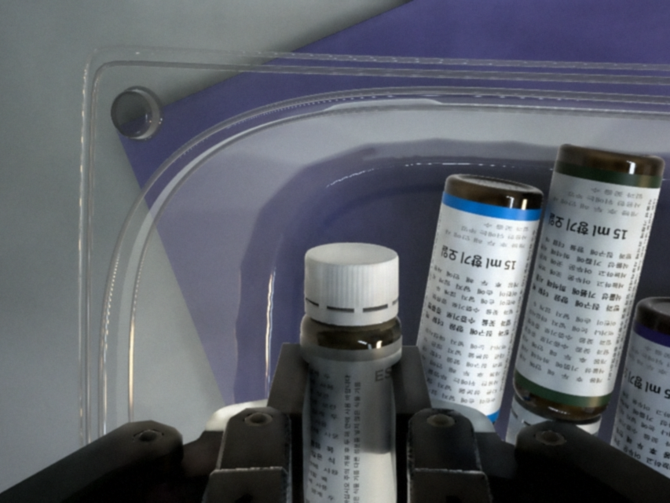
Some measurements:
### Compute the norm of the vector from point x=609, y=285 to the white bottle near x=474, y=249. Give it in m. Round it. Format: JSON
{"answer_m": 0.03}

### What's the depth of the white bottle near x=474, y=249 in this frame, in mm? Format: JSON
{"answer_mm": 160}

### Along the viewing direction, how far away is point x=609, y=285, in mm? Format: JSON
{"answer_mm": 154}

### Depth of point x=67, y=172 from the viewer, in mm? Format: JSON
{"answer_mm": 217}

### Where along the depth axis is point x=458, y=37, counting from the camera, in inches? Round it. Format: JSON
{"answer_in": 7}

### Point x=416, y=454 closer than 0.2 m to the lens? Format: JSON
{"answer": true}

